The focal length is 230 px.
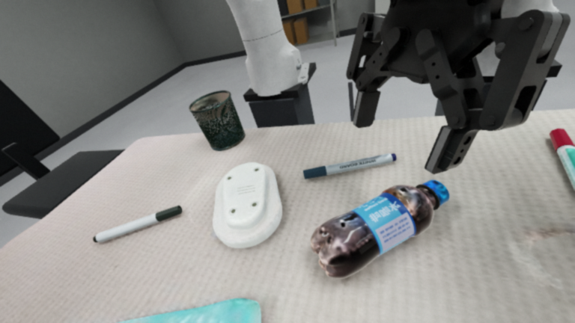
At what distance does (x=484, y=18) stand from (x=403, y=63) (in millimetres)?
54

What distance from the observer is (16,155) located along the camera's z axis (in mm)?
1107

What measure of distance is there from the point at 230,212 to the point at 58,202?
109.6 centimetres

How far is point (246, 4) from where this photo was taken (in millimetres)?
508

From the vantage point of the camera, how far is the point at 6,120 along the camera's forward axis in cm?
109.6

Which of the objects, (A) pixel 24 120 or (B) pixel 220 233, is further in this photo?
(A) pixel 24 120

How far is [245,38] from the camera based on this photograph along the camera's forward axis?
0.564m

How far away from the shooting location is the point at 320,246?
0.737 feet

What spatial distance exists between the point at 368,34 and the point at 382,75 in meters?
0.039

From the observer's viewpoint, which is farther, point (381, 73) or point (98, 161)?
point (98, 161)

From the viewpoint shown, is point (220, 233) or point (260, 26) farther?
point (260, 26)

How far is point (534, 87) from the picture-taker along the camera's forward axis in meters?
0.125

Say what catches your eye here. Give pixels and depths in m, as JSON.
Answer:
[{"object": "white marker", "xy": [332, 169], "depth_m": 0.349}, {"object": "brown cola bottle", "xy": [385, 215], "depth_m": 0.224}, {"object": "dark pen cup", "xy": [233, 138], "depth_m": 0.484}]

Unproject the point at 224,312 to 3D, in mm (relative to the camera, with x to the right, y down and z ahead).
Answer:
(-65, 156, 235)

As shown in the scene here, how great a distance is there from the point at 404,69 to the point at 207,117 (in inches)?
14.17

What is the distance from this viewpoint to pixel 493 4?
12.8 centimetres

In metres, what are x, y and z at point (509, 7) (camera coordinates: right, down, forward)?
(0.372, -0.258, 0.382)

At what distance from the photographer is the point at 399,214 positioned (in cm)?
22.5
